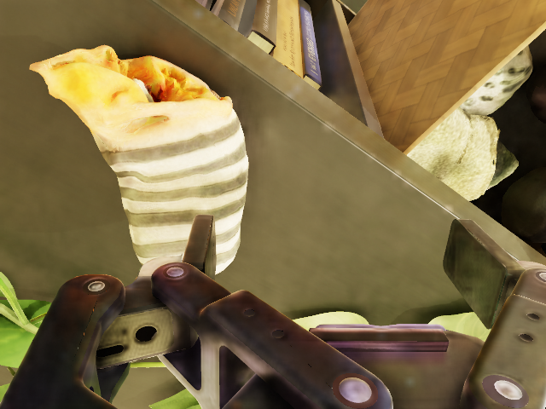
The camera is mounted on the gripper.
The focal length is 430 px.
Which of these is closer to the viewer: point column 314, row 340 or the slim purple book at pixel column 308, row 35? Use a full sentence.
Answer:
Of point column 314, row 340 and the slim purple book at pixel column 308, row 35, the lower depth value goes to point column 314, row 340.
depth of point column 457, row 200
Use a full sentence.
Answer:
The distance from the camera to point column 457, row 200 is 0.274 m.
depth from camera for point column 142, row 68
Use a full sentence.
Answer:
The estimated depth of point column 142, row 68 from the camera is 0.191 m.
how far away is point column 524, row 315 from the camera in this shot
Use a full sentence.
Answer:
The distance between the lens and point column 524, row 315 is 0.092 m.
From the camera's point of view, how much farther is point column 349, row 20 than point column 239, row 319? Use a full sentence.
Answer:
Depth-wise, point column 349, row 20 exceeds point column 239, row 319 by 0.454 m.
